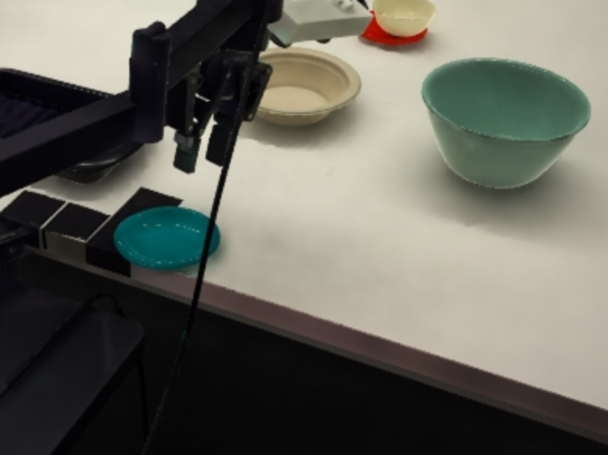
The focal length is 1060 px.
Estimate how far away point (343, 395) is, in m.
1.909
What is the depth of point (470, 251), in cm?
101.2
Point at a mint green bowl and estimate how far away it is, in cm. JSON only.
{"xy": [507, 125], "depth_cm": 115.9}
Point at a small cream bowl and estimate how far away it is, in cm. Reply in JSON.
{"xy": [417, 16], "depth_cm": 139.6}
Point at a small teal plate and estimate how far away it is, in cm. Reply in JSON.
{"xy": [164, 232], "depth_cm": 102.9}
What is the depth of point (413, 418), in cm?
186.4
